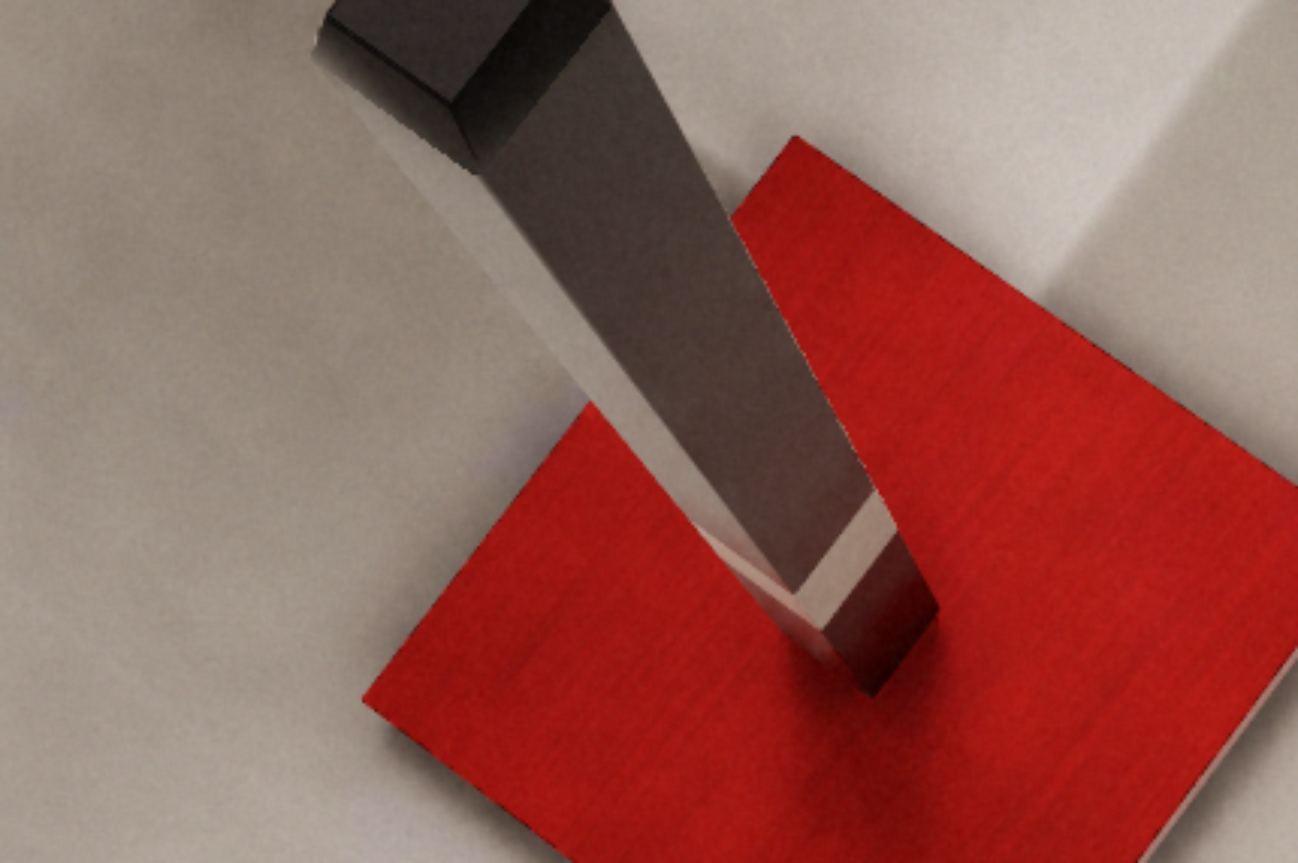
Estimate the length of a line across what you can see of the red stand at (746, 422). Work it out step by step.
Actual size: about 7.6 cm
Edge pixels: (477, 787), (903, 211)
Apparent size = sqrt((903 - 477)^2 + (787 - 211)^2) = 716 px
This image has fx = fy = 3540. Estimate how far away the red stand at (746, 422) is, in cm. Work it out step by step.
Depth = focal length * actual size / apparent size = 3540 * 7.6 / 716 = 37.6 cm
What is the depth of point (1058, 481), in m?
0.369
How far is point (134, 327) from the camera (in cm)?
39.1
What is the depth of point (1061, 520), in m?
0.368
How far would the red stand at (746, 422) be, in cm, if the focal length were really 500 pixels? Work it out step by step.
Depth = focal length * actual size / apparent size = 500 * 7.6 / 716 = 5.3 cm
